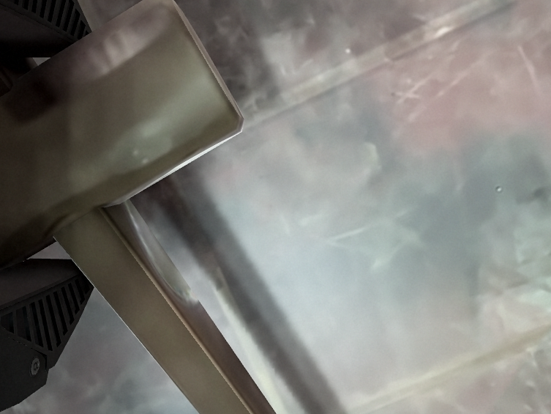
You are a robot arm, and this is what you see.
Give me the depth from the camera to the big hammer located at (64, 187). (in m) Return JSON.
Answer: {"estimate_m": 0.162}
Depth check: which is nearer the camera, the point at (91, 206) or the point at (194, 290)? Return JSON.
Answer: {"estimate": "point at (91, 206)"}
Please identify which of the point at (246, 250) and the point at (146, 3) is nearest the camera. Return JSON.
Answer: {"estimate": "point at (146, 3)"}
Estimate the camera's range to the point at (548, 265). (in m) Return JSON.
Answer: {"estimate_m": 0.250}
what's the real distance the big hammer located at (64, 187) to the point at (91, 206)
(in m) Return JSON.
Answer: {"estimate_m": 0.011}
